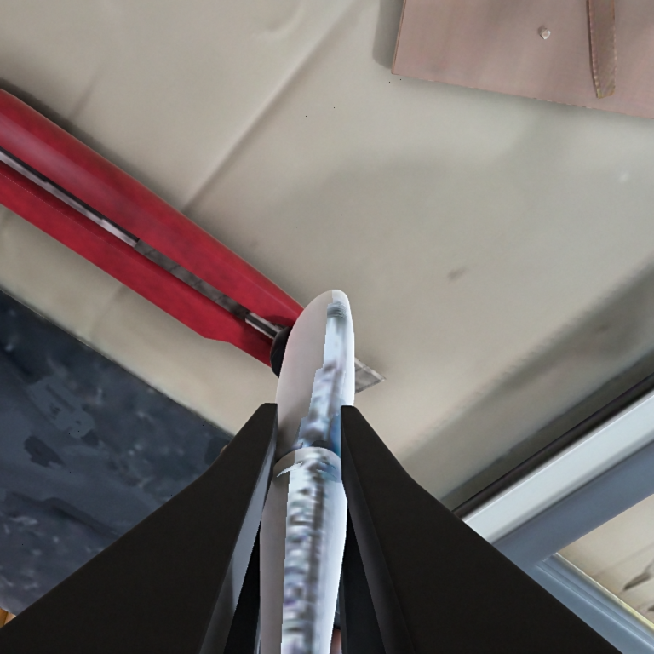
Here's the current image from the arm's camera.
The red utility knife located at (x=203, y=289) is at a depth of 19.8 centimeters.
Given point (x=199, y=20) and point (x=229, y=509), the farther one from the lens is point (x=199, y=20).
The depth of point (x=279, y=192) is 19.0 centimeters.
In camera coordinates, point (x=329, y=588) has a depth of 8.3 centimeters.
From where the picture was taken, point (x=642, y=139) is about 18.4 centimeters away.
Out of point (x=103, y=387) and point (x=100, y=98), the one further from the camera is point (x=103, y=387).
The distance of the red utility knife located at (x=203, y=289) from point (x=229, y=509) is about 13.7 centimeters.
